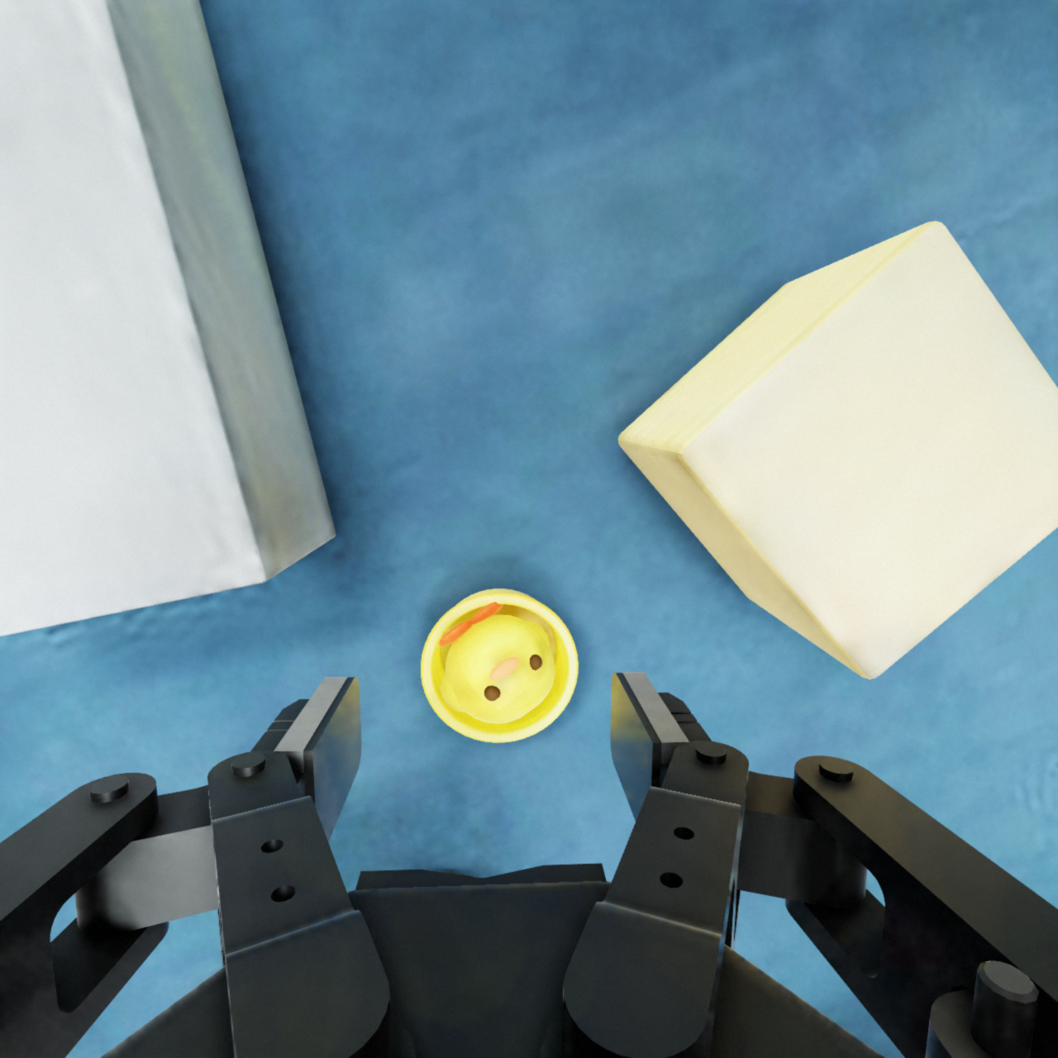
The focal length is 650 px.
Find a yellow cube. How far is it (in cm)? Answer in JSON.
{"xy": [812, 507], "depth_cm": 14.1}
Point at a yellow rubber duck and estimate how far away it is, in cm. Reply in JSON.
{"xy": [483, 674], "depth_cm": 18.3}
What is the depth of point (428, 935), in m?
0.072
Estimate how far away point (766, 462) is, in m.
0.139
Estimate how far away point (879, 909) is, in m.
0.101
